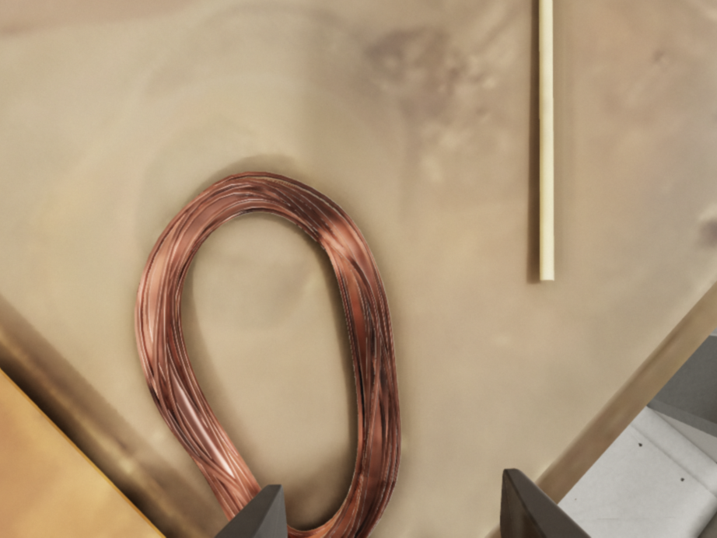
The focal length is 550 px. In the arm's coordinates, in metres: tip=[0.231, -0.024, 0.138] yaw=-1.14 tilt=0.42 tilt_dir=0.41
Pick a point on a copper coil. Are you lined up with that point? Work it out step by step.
Copper coil: pixel (364, 331)
Spot straight below the gripper: (393, 438)
Error right in the picture ≈ -0.008 m
Error up in the picture ≈ 0.029 m
Picture right, in the arm's axes = (cos(yaw), sin(yaw)) = (cos(-1.14), sin(-1.14)) = (0.418, -0.909)
Picture up, in the arm's axes = (-sin(yaw), cos(yaw)) = (0.909, 0.418)
Move = error right × picture right + error up × picture up = -0.008 × (0.418, -0.909) + 0.029 × (0.909, 0.418) = (0.023, 0.019) m
Goal = tip + move = (0.231, -0.024) + (0.023, 0.019) = (0.254, -0.005) m
Length of the move = √(0.023² + 0.019²) = 0.030 m
Lined up (within 0.02 m)? 0.030 ≥ 0.02, so no
